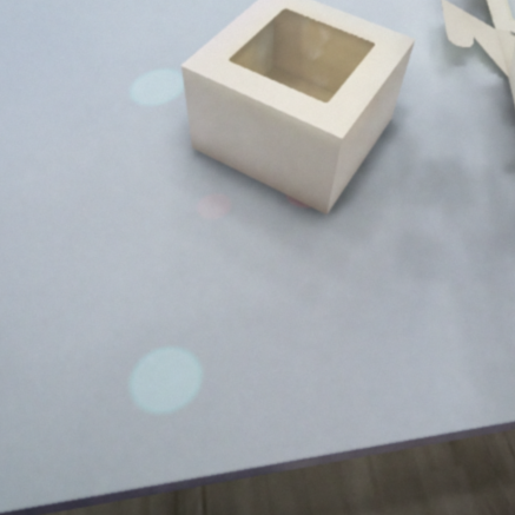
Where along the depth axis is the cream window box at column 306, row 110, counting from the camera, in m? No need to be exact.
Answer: 0.33 meters.
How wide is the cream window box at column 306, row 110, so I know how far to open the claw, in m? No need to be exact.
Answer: 0.15 meters.
